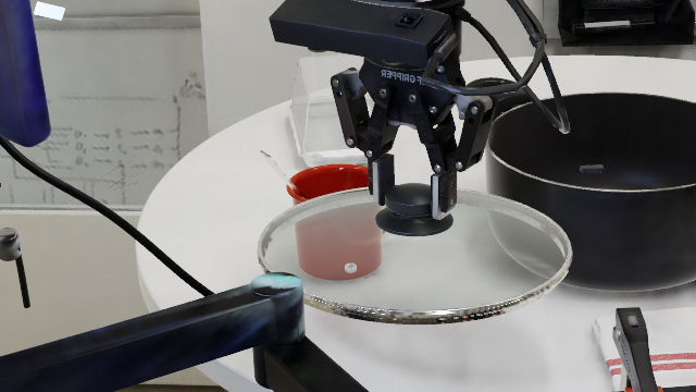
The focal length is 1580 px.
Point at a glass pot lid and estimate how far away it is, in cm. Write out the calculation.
Position in the image: (342, 276)
Edges: (256, 253), (571, 253)
Size in pixels = 571 − 256 = 315 px
Actual size ≈ 24.4 cm
Depth = focal length × actual size ÷ size in pixels = 1580 × 24.4 ÷ 315 = 122.4 cm
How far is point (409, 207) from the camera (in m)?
1.21
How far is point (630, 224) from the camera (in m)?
1.34
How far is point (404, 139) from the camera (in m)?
1.74
